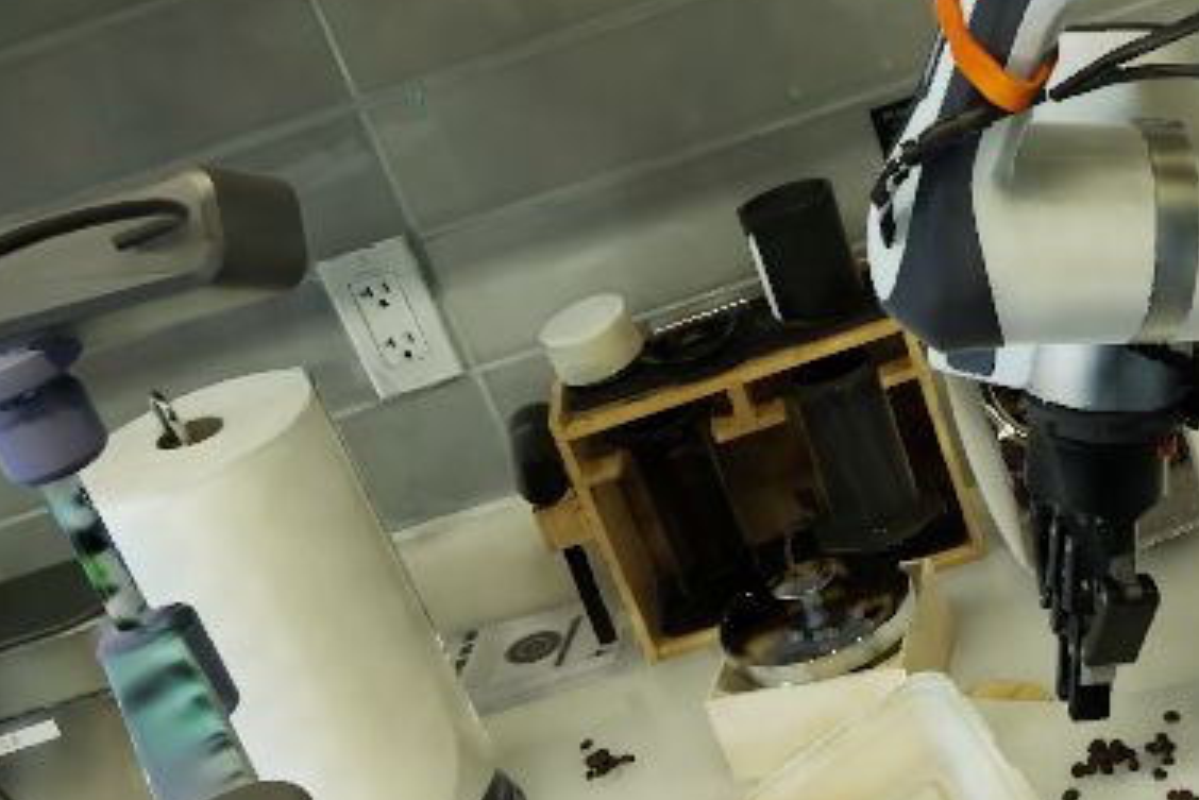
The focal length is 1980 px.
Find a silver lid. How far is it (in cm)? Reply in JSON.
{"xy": [811, 610], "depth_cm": 124.7}
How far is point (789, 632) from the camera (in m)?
1.23
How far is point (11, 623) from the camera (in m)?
1.27
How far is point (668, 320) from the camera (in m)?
1.40
